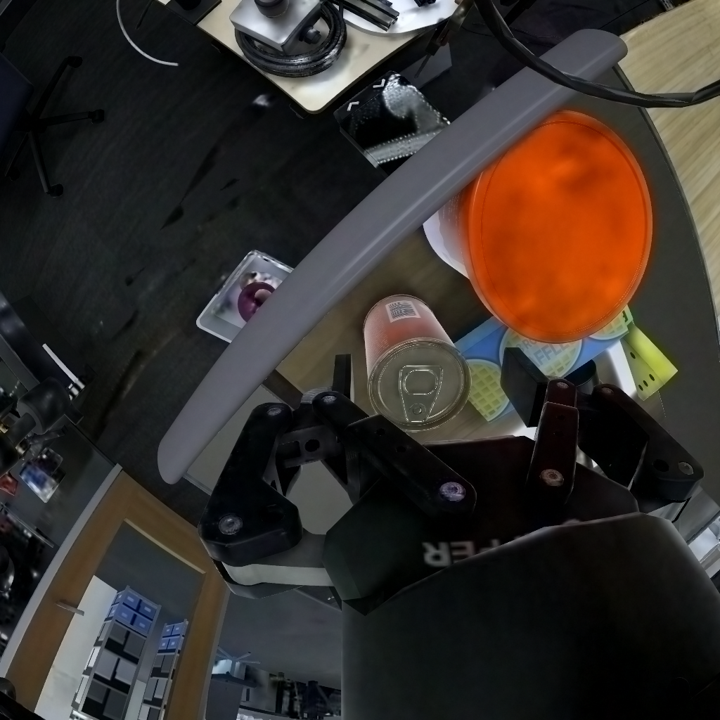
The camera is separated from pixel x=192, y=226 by 45.4 inches.
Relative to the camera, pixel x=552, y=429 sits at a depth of 3.4 inches.
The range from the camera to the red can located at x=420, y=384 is 6.9 inches.
